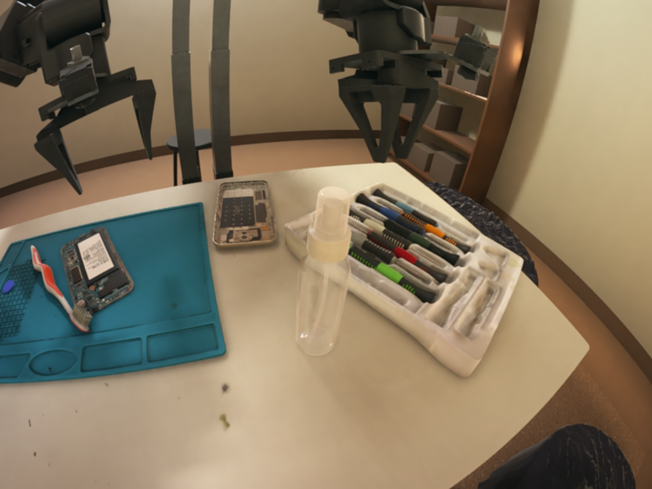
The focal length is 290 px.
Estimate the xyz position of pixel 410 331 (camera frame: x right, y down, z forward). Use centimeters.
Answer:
(7.2, 7.4, 23.4)

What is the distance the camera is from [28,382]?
13.3 centimetres

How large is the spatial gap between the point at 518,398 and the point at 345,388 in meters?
0.151

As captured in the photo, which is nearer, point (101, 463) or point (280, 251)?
point (101, 463)

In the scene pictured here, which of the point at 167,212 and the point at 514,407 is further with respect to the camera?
the point at 167,212

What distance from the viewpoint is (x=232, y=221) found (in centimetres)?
33.7

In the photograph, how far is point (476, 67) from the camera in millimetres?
167

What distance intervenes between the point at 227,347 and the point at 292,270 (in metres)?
0.103

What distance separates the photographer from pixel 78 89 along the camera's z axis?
0.423ft

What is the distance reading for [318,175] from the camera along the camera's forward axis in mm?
458

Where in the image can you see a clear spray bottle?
(325, 260)

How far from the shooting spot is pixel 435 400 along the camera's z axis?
0.188 metres

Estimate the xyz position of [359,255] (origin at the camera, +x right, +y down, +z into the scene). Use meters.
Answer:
(0.033, 0.011, 0.285)

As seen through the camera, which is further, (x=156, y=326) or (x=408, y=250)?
(x=408, y=250)

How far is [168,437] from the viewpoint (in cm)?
14.5

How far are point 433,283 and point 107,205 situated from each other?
44.4 cm

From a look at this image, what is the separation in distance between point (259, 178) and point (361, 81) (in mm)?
250

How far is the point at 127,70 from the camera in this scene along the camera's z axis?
0.189 meters

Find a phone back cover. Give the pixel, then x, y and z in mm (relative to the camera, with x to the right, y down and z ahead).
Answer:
(242, 218), at (-102, -31, 343)
